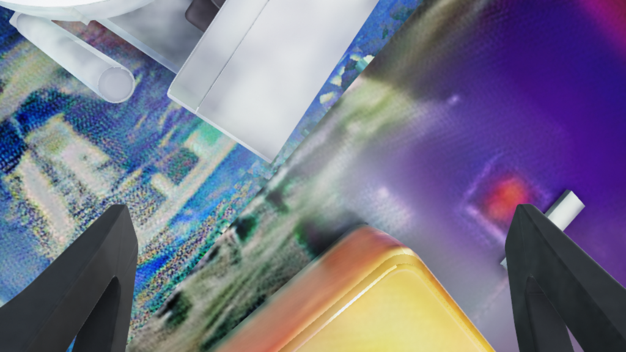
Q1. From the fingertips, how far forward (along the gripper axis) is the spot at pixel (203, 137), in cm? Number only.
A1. 13.7

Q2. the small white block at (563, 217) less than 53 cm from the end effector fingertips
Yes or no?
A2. Yes

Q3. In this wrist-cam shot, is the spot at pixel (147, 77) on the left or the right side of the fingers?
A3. left

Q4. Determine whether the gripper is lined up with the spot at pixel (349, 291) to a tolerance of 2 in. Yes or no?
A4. No

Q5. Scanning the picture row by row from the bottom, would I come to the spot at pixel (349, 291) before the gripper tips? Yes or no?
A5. Yes

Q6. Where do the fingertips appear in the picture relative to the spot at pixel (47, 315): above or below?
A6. Above

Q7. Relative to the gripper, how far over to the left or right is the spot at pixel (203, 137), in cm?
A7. 5.3 left

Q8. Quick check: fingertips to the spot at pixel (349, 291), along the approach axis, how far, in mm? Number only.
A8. 60

